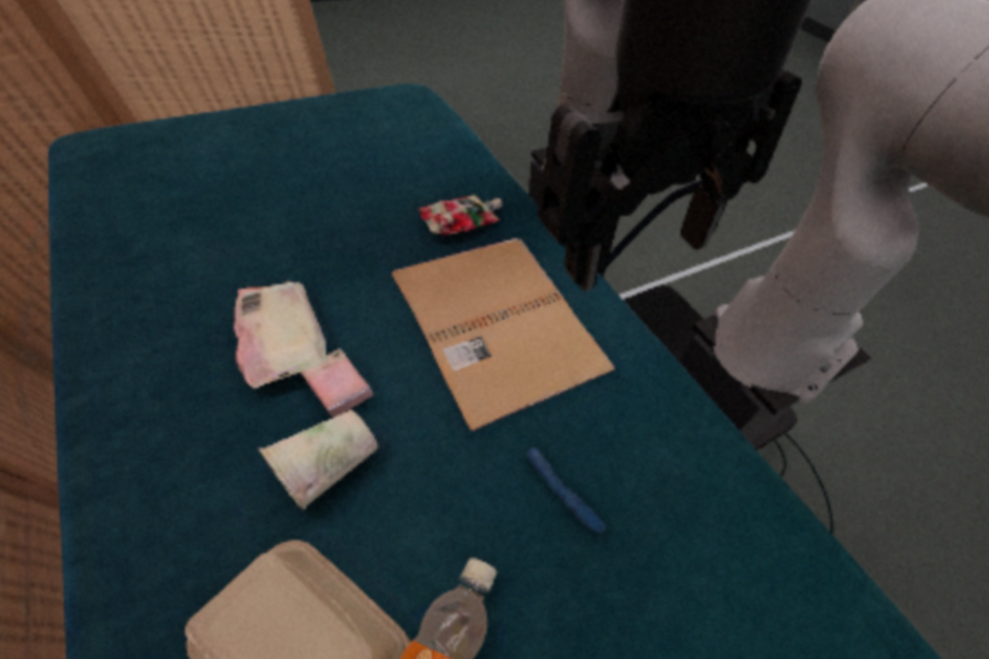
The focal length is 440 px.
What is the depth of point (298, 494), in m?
0.422
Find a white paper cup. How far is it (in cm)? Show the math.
Location: (305, 479)
Endpoints: (305, 430), (341, 477)
Size in the image = √((341 − 305)² + (477 − 430)²) = 59 px
True size ≈ 6.0 cm
Depth = focal length × true size / size in the image = 440 × 6.0 / 59 = 44.7 cm
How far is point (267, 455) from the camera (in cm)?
41.9
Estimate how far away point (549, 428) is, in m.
0.543
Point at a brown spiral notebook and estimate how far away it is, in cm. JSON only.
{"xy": [474, 294], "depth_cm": 64.7}
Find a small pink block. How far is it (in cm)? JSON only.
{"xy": [338, 369], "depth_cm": 53.5}
